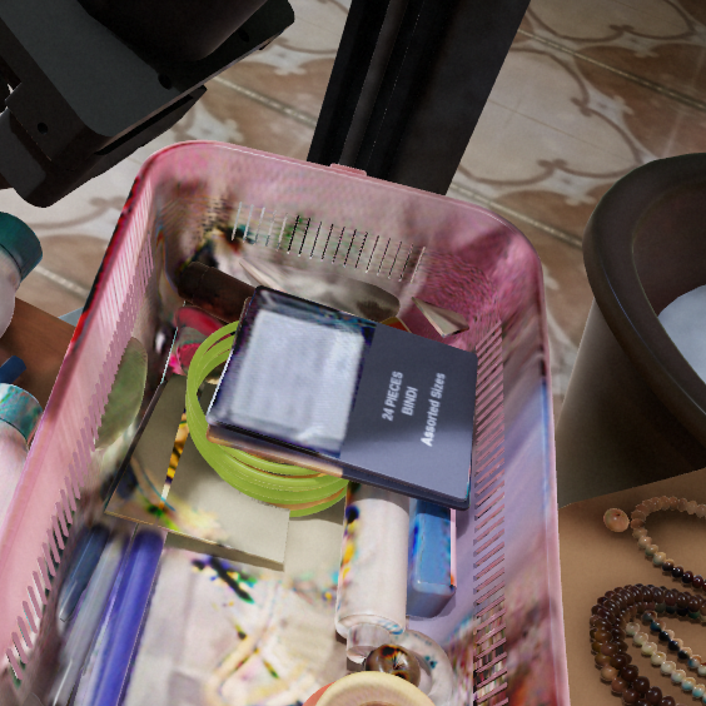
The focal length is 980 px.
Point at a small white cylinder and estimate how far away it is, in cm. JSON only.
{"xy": [387, 536], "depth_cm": 30.8}
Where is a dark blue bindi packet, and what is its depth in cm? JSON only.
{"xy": [276, 379], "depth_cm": 32.9}
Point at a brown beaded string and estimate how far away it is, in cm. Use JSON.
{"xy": [610, 612], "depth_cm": 32.4}
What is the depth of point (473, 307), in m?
0.378
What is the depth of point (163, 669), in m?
0.291
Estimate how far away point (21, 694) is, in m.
0.266
